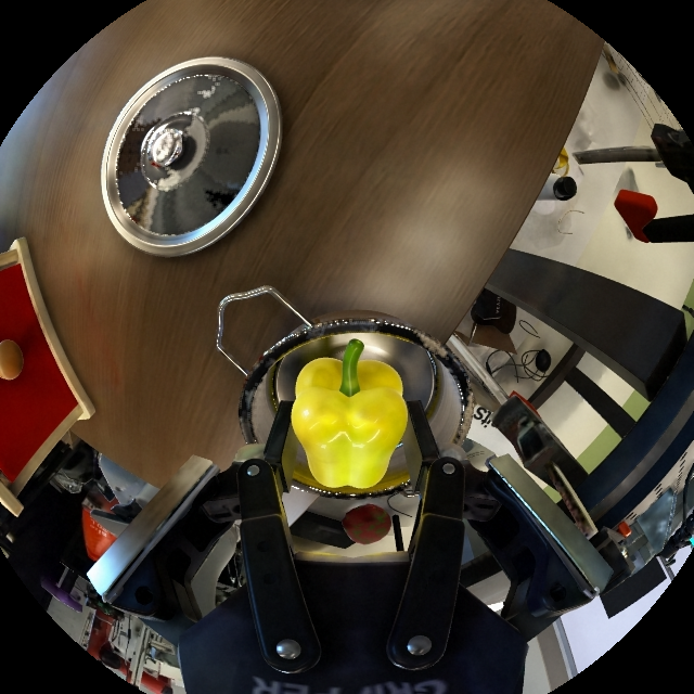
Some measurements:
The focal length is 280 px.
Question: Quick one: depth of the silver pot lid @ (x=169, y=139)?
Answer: Approximately 7.1 cm.

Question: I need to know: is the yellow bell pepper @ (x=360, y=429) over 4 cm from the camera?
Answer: Yes.

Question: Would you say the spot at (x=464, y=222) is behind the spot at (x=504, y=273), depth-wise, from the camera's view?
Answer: No.

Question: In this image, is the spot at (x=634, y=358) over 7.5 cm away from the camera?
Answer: Yes.

